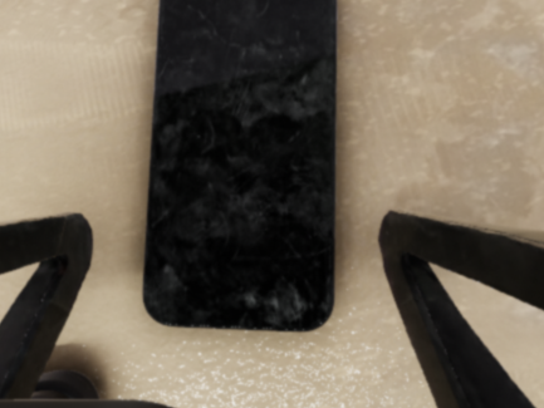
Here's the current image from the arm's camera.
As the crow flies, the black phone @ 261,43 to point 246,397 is 137 mm.
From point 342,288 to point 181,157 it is 81 mm.
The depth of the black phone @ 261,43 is 126 mm.
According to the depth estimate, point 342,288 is 130 mm from the camera.
